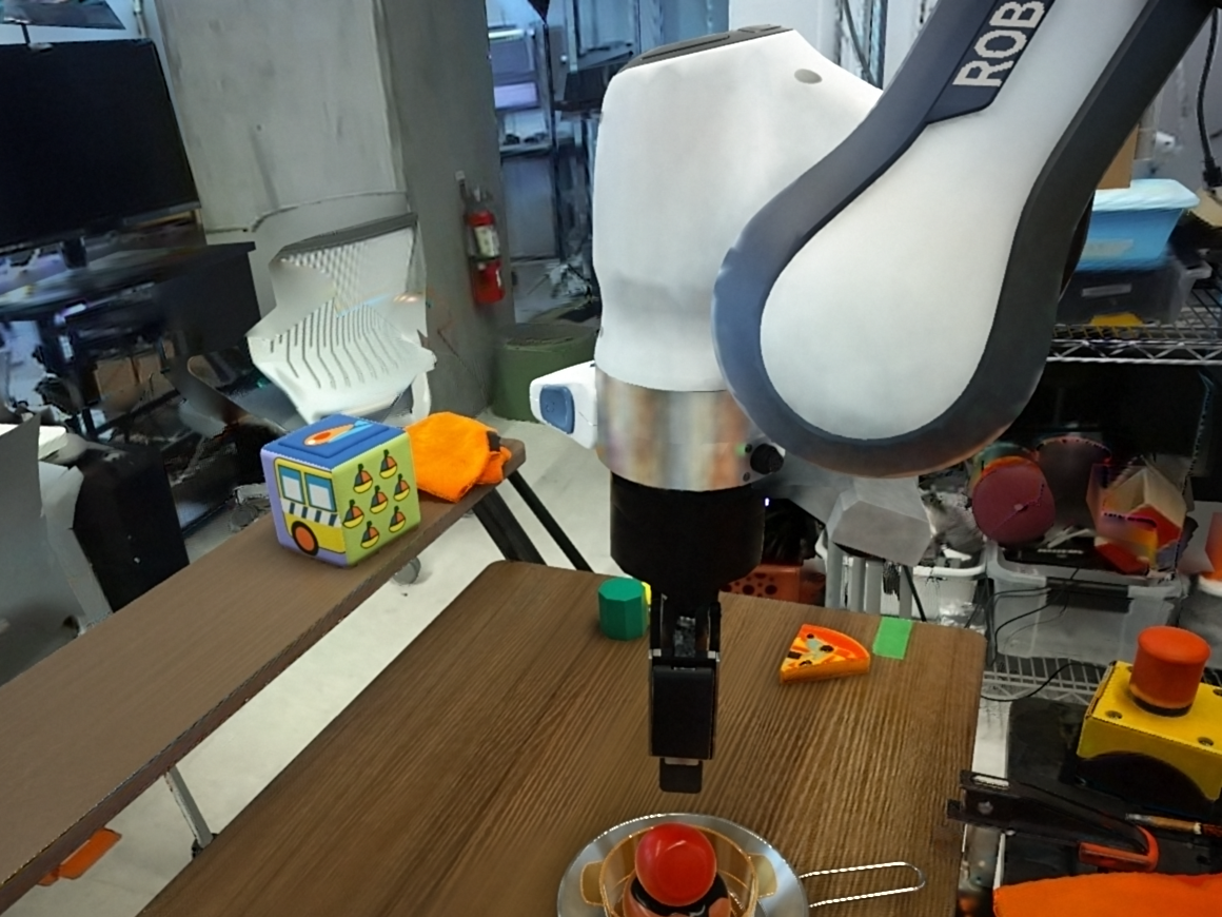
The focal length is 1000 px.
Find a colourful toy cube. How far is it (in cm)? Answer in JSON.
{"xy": [352, 467], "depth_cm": 69.2}
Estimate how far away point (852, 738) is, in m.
0.70
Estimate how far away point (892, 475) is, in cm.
32.5
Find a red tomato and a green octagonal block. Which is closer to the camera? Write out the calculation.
Red tomato: at (678, 846), depth ≈ 52.4 cm
Green octagonal block: at (629, 604), depth ≈ 82.2 cm
Compare the depths: 52.4 < 82.2
Answer: red tomato
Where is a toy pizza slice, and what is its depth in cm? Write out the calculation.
Location: (802, 660)
Endpoints: (787, 656), (861, 645)
Size in pixels = √((861 − 787)² + (656 − 645)²) = 75 px
Physical size ≈ 6.0 cm
Distance from the camera = focal length × physical size ÷ size in pixels = 1000 × 6.0 ÷ 75 = 80.0 cm
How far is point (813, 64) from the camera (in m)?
0.37
